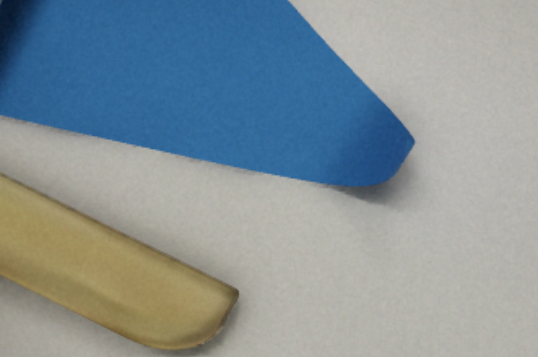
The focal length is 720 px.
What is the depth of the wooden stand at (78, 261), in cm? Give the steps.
Actual size ≈ 3.0 cm
Edges: (58, 303), (99, 220)
Size in pixels = √((99 − 58)² + (303 − 220)²) = 93 px
Depth = focal length × actual size / size in pixels = 720 × 3.0 / 93 = 23.2 cm
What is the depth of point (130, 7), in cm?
24.6
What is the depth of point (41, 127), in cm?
24.7
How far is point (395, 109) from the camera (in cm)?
24.7
